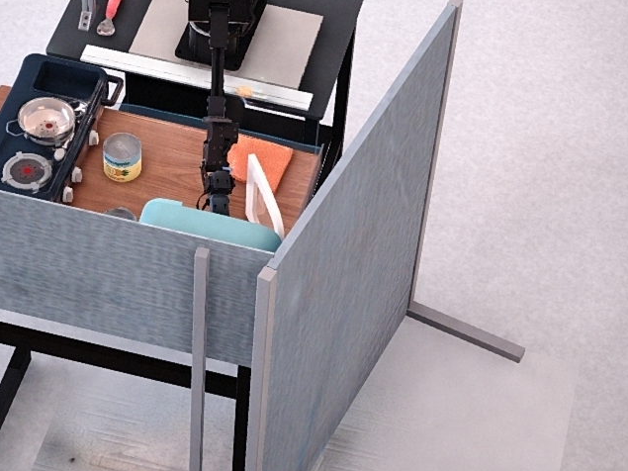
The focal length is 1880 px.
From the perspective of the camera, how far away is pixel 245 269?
9.673 feet

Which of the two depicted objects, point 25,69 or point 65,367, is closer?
point 25,69

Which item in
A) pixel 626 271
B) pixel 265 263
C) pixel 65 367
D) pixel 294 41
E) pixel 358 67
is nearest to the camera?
pixel 265 263

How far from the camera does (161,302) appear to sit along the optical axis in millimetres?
3061

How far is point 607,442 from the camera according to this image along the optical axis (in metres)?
3.793

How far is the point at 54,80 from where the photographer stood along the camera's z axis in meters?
3.386

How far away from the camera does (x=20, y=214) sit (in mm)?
2982

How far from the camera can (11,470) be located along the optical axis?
12.003 feet

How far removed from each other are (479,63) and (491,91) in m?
0.095

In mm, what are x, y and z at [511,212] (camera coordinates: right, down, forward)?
(440, -52, 4188)

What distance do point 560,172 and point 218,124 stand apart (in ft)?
4.491

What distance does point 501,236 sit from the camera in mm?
4138

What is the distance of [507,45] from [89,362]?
1654 mm

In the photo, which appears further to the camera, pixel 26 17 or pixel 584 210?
pixel 26 17

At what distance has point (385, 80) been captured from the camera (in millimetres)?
4437

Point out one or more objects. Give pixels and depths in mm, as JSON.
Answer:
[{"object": "pot", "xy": [59, 115], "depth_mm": 3274}, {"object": "spoon", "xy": [107, 31], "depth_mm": 3506}]

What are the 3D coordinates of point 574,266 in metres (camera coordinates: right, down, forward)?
(0.565, 0.068, 4.095)

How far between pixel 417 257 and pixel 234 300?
2.937ft
